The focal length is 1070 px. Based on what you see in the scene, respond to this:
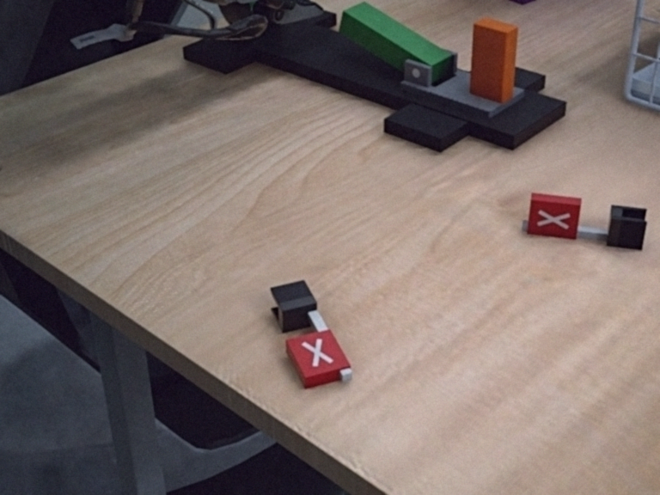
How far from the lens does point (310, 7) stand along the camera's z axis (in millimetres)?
759

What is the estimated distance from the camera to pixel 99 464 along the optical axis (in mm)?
970

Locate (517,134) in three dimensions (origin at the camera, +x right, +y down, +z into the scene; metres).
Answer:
(0.117, -0.071, 0.669)

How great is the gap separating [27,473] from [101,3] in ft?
1.736

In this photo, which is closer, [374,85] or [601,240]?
[601,240]

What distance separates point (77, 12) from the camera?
119.2 cm

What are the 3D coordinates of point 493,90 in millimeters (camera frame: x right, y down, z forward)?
(106, -102, 693)

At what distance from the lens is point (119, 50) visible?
1.209 meters

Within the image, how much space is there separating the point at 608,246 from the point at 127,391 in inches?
13.09

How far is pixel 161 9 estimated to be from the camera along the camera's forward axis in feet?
3.685

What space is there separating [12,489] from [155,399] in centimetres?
21.8

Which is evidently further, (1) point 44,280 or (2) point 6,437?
(1) point 44,280

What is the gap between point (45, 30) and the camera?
116.2cm

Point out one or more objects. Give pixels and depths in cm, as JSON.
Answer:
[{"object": "holder", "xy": [505, 89], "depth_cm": 69.1}, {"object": "red block", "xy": [313, 355], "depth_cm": 49.3}]

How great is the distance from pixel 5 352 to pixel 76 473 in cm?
14.4

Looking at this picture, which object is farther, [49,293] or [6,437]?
[49,293]

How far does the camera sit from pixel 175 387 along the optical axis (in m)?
1.174

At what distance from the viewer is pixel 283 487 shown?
1094 mm
